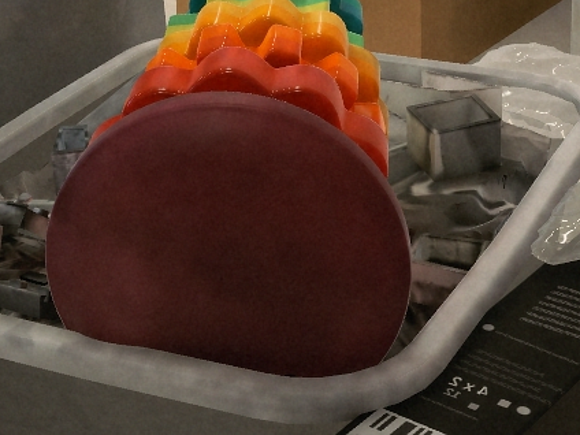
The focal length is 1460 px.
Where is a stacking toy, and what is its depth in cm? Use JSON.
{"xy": [263, 193], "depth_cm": 57.6}
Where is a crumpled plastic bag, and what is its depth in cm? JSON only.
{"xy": [567, 237], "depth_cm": 66.4}
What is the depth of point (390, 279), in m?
0.598
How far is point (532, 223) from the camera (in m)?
0.693
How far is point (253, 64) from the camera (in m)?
0.623
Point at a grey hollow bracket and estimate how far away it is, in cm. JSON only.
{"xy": [449, 136], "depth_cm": 76.3}
